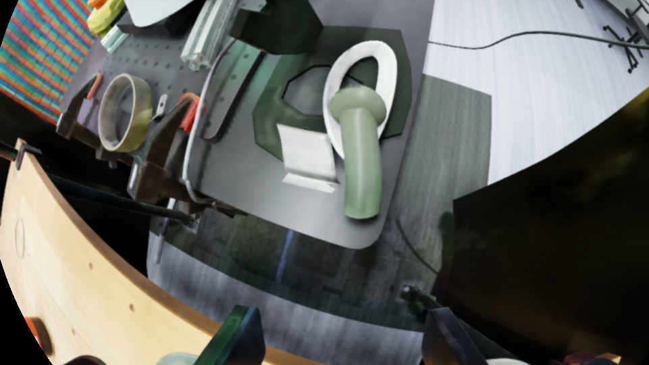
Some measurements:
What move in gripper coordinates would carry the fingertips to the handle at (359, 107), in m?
right by 0.011, then up by 0.089, then forward by 0.095
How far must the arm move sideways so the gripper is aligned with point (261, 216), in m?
left by 0.064
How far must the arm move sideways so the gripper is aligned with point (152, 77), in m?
left by 0.220
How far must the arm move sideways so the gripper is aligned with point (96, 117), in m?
left by 0.344
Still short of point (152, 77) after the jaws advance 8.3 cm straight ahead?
yes
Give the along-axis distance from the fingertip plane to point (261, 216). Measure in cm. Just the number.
11.1
